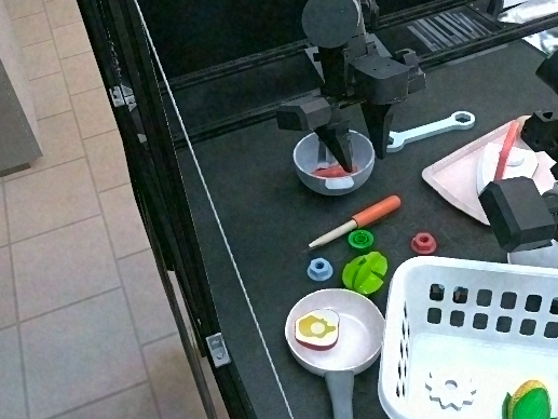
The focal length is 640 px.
[request] i need the depth for the white gear at x=449, y=399
A) 0.4 meters
B) 0.7 meters
[reply] B) 0.7 meters
[request] i need the depth for the spot at pixel x=190, y=388
A) 1.6 meters
B) 1.0 meters
[reply] A) 1.6 meters
[request] i need the depth for the blue nut at x=315, y=273
A) 1.8 meters
B) 4.0 meters
C) 0.8 meters
D) 8.6 meters
[reply] C) 0.8 meters
[request] i need the depth for the spot at pixel x=77, y=211
A) 10.2 meters
B) 1.0 meters
C) 2.1 meters
D) 4.7 meters
[reply] C) 2.1 meters
[request] i need the depth for the spot at pixel x=28, y=387
A) 1.7 meters
B) 6.1 meters
C) 0.9 meters
D) 3.2 meters
[reply] A) 1.7 meters
